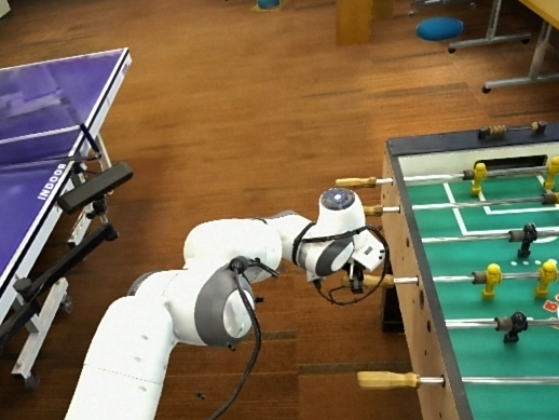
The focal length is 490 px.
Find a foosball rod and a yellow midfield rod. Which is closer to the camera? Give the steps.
Foosball rod: at (416, 382), depth ~ 101.0 cm
Yellow midfield rod: at (489, 274), depth ~ 118.0 cm
Comparison: 101.0 < 118.0
Closer: foosball rod
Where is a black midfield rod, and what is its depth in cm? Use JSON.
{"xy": [517, 320], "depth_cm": 105.9}
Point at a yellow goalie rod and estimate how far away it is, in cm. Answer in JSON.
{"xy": [480, 175], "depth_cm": 147.9}
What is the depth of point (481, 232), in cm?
141.7
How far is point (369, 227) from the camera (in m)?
0.986
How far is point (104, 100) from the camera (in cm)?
263.3
